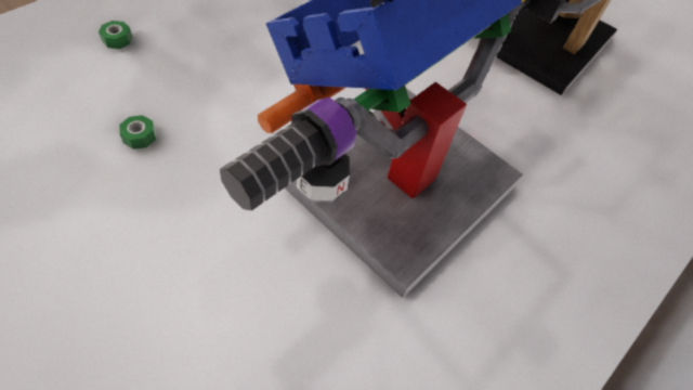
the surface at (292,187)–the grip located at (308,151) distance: 15.2 cm.
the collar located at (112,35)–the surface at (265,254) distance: 26.9 cm.
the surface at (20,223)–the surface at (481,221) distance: 35.1 cm.
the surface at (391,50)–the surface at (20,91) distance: 35.9 cm.
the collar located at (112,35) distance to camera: 47.0 cm.
